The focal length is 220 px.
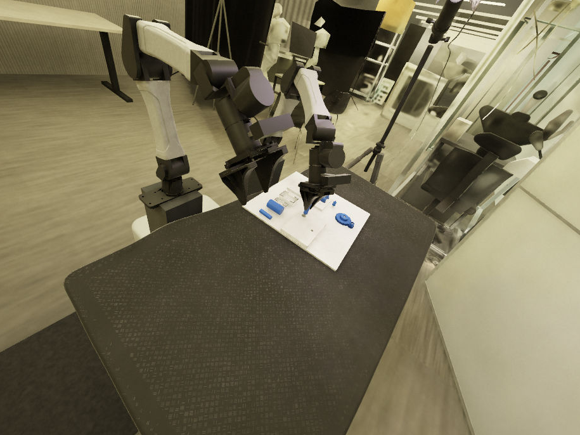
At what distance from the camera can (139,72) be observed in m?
0.503

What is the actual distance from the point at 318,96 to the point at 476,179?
1.849m

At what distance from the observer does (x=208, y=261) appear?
1.958 feet

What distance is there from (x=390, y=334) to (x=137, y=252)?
68.9 cm

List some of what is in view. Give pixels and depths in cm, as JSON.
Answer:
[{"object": "office chair", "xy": [467, 172], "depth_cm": 191.1}]

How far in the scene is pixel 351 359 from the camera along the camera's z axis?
0.523 metres

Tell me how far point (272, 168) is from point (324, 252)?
0.352 meters

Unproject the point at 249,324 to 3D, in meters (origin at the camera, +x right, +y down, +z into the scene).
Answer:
(-0.095, 0.246, 0.512)

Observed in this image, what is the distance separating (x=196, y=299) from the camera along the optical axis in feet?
1.695

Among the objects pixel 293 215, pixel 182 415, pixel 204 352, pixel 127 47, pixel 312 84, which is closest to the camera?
pixel 182 415

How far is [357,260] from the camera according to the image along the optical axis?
759mm

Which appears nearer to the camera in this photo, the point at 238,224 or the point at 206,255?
the point at 206,255

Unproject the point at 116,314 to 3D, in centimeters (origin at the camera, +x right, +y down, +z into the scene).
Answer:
(-36.2, 20.2, 44.8)

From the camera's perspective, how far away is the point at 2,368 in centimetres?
82.7

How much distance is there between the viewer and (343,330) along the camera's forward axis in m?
0.569

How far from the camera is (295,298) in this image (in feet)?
1.941

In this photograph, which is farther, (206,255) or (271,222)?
(271,222)

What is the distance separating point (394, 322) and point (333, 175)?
434mm
